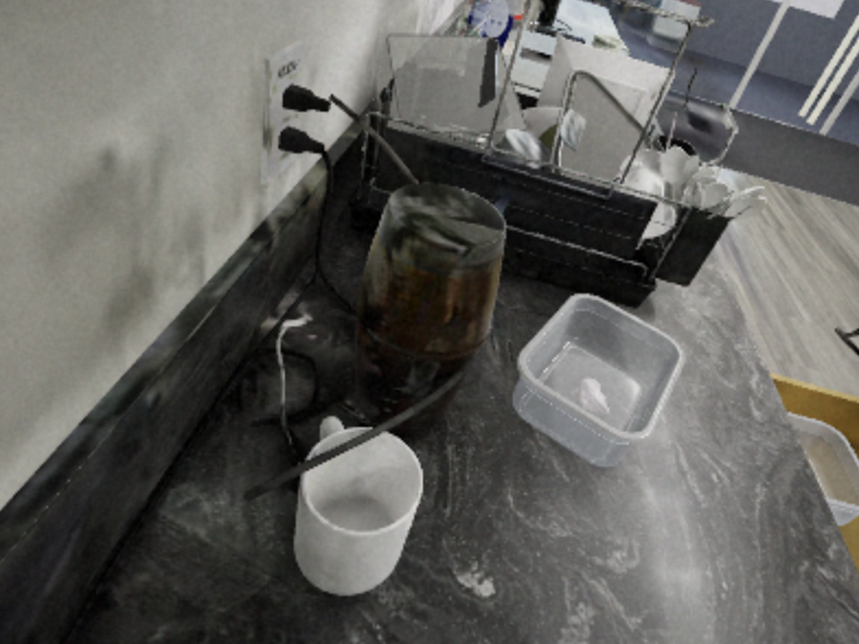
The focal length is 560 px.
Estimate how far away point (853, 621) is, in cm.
46.2
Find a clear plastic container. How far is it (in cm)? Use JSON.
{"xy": [634, 380], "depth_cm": 63.5}
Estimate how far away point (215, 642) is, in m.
0.345
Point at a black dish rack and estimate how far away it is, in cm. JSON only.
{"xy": [546, 220], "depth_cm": 69.7}
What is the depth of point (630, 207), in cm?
67.4
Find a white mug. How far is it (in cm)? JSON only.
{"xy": [369, 520], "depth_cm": 42.3}
